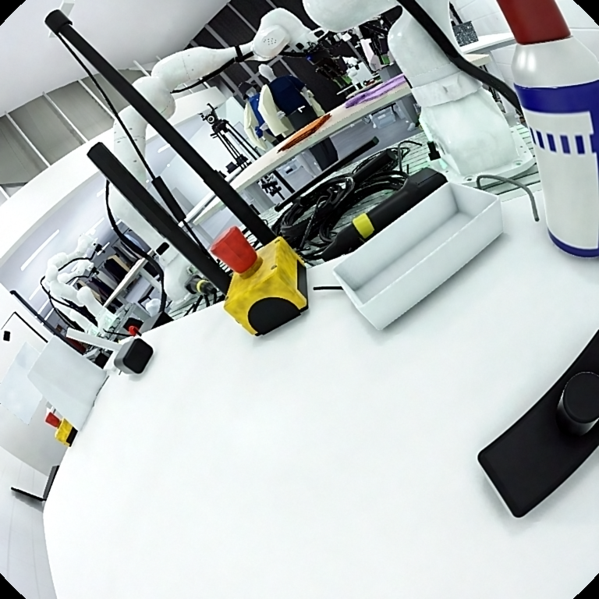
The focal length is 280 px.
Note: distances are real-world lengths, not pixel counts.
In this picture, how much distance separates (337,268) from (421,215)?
0.082 m

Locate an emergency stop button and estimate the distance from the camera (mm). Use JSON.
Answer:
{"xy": [264, 277], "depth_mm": 233}

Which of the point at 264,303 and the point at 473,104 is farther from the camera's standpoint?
the point at 473,104

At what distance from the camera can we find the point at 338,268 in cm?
21.3

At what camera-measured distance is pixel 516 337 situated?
0.379ft

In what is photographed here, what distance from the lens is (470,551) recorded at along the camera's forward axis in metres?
0.064

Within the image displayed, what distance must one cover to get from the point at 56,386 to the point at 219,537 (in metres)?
0.633

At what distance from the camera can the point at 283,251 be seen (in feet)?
0.861

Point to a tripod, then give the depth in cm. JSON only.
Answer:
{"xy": [209, 117], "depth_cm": 178.1}

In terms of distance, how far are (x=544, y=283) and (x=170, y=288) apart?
0.836m

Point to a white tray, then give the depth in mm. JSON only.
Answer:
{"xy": [457, 228], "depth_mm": 193}

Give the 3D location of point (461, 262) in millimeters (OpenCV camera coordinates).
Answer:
(108, -25, 165)

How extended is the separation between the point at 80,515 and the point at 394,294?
533 millimetres

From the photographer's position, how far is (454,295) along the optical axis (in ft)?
0.529

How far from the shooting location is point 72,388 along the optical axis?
51.2 centimetres

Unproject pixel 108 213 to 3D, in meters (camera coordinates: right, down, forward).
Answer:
(-0.594, -0.268, 0.702)

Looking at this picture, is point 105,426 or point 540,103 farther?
point 105,426

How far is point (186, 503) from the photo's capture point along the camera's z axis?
17.2 cm

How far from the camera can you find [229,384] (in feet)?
0.818

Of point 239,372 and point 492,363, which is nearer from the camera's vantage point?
point 492,363
